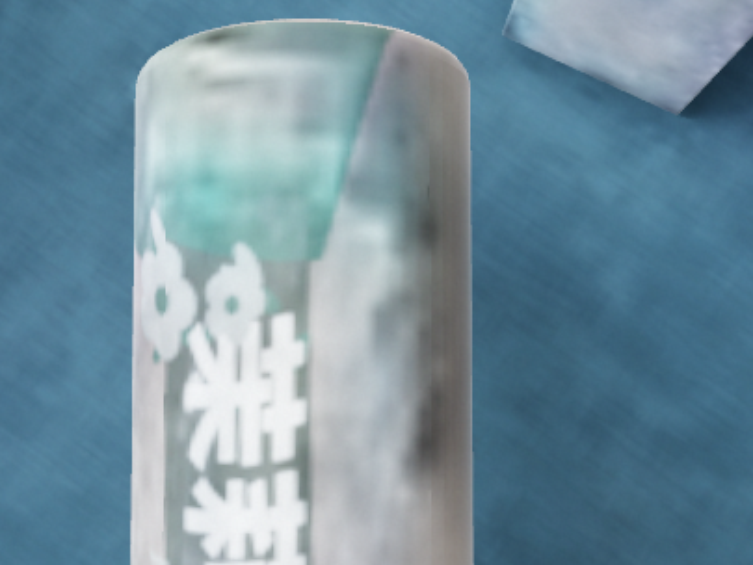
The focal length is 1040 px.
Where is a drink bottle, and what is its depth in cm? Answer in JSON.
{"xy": [309, 342], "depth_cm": 13.7}
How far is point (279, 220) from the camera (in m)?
0.138
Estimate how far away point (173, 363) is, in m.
0.145
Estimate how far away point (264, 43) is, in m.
0.140
